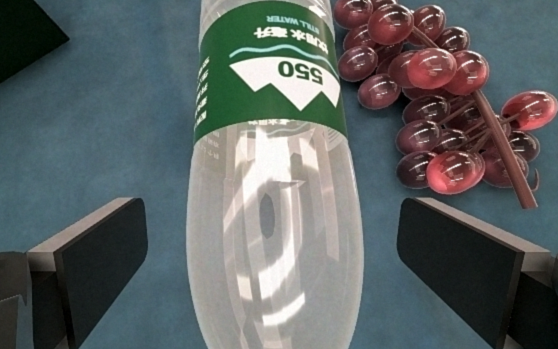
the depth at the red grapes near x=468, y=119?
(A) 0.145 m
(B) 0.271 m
A
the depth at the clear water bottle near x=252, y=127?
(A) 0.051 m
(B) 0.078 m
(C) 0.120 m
B
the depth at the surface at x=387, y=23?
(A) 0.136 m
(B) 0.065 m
A
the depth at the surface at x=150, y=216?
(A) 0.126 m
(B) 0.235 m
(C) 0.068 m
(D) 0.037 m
A
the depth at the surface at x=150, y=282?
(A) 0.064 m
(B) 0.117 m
B
